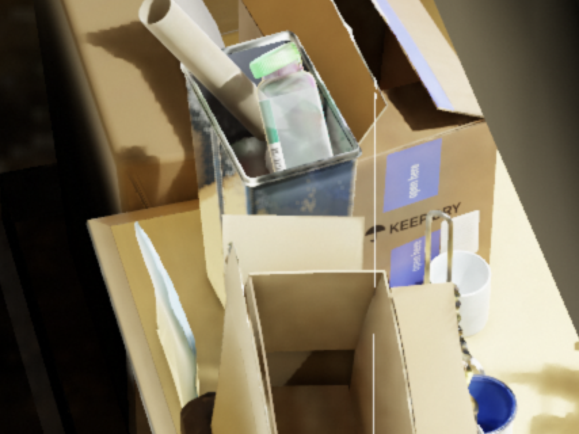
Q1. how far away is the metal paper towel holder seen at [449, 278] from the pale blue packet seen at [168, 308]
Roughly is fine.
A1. about 33 cm

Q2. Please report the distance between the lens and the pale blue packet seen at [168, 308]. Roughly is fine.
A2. about 435 cm

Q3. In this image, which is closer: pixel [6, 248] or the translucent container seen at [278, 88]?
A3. the translucent container seen at [278, 88]

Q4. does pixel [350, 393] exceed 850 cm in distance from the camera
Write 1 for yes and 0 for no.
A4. 0

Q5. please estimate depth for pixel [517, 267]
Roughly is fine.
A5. about 467 cm

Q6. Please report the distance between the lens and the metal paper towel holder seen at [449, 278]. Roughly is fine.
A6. about 437 cm

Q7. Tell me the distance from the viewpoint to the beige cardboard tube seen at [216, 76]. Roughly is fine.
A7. about 437 cm

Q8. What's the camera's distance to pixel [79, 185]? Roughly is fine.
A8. about 525 cm

